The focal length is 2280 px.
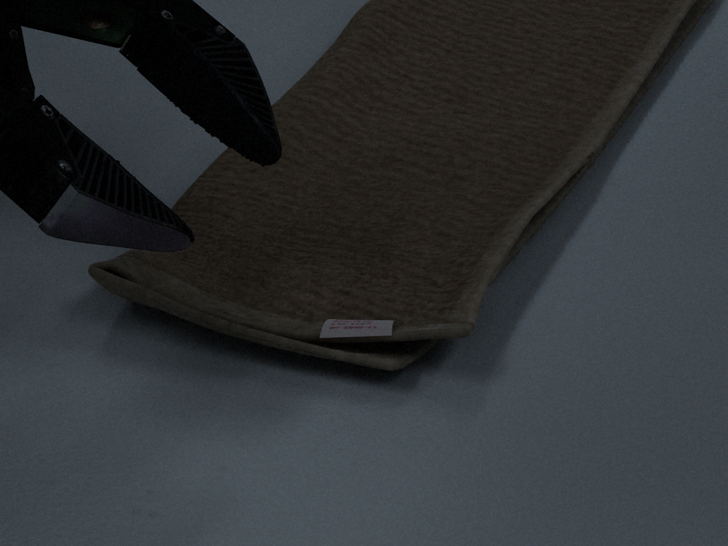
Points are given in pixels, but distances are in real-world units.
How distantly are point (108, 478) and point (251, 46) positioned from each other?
383 millimetres

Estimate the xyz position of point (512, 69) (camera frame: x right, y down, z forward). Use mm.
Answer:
(73, -99, 1110)

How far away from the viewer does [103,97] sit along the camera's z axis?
111.2cm

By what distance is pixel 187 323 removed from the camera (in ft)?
3.038

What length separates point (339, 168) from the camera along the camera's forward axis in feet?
3.365

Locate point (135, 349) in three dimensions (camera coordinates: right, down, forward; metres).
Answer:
(-0.091, 0.031, 0.909)

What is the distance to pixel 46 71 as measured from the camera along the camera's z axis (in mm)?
1139

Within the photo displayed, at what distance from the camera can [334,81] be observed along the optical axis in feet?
3.570

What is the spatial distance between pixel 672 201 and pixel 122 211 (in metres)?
0.296

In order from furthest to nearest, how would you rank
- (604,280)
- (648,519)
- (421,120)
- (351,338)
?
1. (421,120)
2. (604,280)
3. (351,338)
4. (648,519)

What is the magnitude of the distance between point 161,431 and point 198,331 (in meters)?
0.073

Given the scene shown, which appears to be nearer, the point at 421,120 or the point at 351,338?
the point at 351,338

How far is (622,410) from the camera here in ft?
2.845

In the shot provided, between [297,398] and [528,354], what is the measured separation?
96 mm

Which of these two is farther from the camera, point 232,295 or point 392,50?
point 392,50

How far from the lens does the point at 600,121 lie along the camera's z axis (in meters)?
1.056

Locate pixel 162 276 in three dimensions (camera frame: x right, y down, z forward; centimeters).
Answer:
(-8.2, 0.2, 92.1)

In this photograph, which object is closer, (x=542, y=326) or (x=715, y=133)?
(x=542, y=326)

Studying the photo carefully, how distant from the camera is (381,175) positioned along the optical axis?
3.338 feet

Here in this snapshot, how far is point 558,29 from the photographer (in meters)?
1.153

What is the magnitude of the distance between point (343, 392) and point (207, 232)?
0.125 meters

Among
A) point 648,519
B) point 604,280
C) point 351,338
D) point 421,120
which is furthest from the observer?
point 421,120

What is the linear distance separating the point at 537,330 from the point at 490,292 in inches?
1.39
